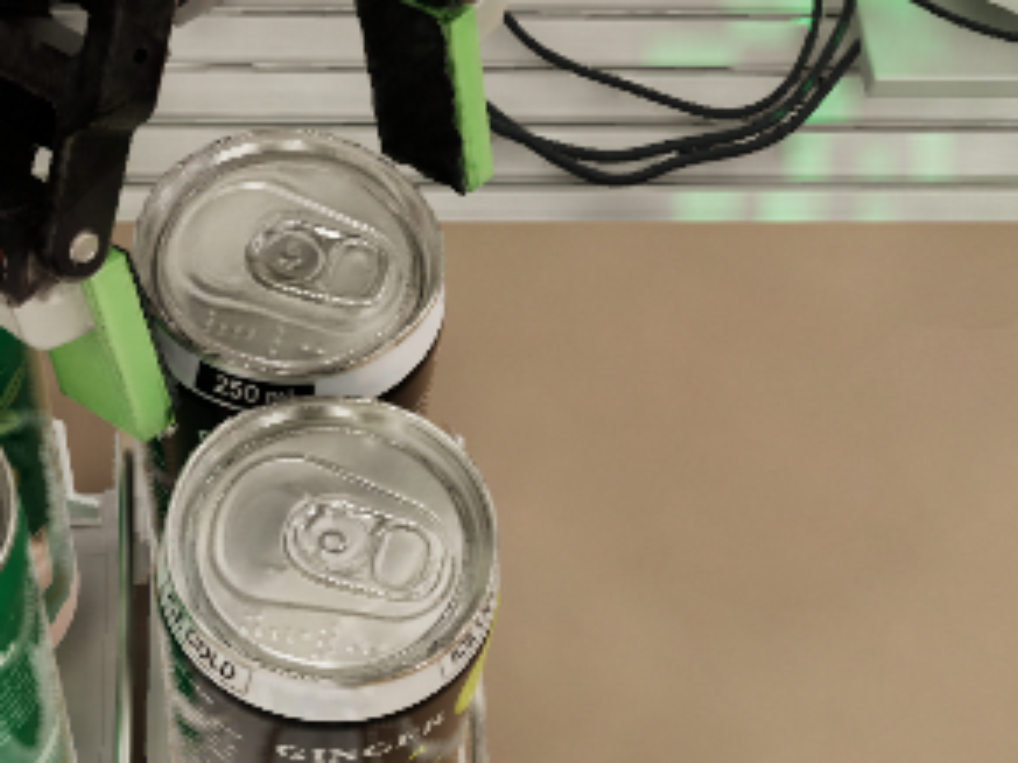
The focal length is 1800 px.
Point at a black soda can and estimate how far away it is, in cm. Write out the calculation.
Location: (309, 505)
Opposite edges: (158, 621), (485, 651)
Span in pixels = sqrt((485 - 158)^2 + (651 - 621)^2) = 328 px
Real span ≈ 5.3 cm
Distance = focal length * real span / span in pixels = 1800 * 5.3 / 328 = 29.1 cm
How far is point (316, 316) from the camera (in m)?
0.31
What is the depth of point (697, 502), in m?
0.47
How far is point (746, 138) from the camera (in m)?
0.70
